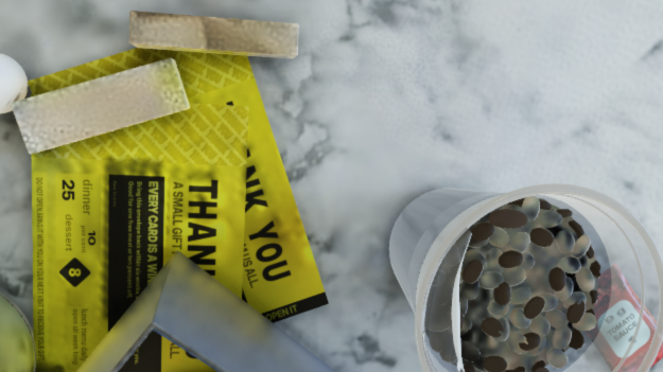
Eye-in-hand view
check: width of the off-white block at (159, 92) < 1 cm?
=> no
What's your best estimate of how long the off-white block at (159, 92) is? Reply in plain English.
=> Approximately 7.7 cm.
